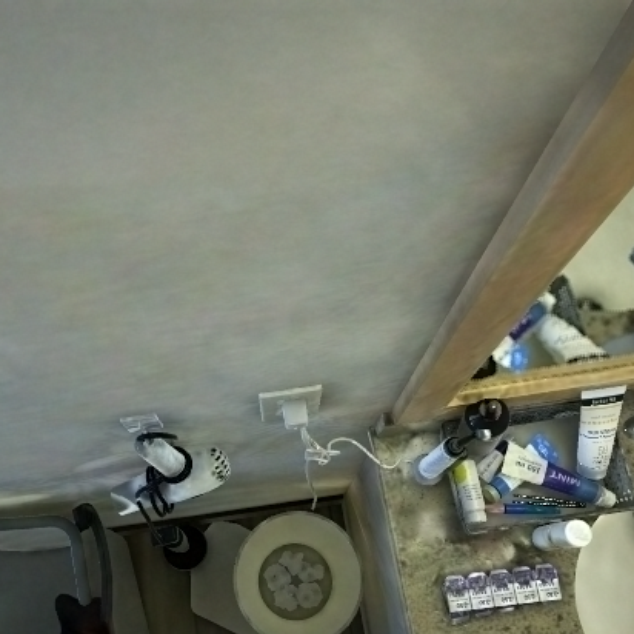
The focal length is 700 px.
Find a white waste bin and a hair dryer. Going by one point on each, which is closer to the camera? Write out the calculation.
White waste bin: at (280, 588), depth ≈ 170.2 cm
Hair dryer: at (160, 483), depth ≈ 97.6 cm
Compare the depths: 97.6 < 170.2
Closer to the camera: hair dryer
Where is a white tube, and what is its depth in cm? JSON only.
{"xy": [597, 430], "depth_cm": 92.2}
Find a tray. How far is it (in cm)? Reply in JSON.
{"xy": [528, 490], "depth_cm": 97.6}
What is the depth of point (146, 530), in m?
1.769
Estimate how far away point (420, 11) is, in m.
0.282
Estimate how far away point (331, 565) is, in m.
1.728
